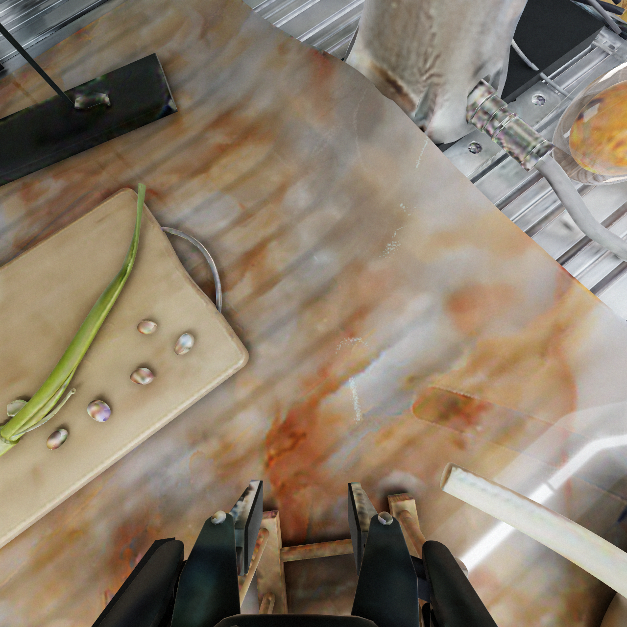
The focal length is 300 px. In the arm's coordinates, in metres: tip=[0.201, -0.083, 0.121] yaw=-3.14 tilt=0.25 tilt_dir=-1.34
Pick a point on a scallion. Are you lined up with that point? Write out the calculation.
Scallion: at (12, 434)
Spot straight below the gripper: (315, 452)
Gap right in the picture: about -0.256 m
Gap up in the picture: about 0.017 m
Picture right, in the arm's axes = (cos(yaw), sin(yaw)) = (cos(-3.14), sin(-3.14)) = (-1.000, -0.002)
Picture up, in the arm's axes = (-sin(yaw), cos(yaw)) = (0.002, -1.000)
Move = gap right * picture right + gap up * picture up = -0.256 * (-1.000, -0.002) + 0.017 * (0.002, -1.000) = (0.256, -0.016) m
Goal = tip + move = (0.201, -0.083) + (0.256, -0.016) = (0.457, -0.099) m
Distance to move = sqrt(0.256^2 + (-0.016)^2) = 0.256 m
Lined up (within 0.02 m)? 0.256 >= 0.02, so no
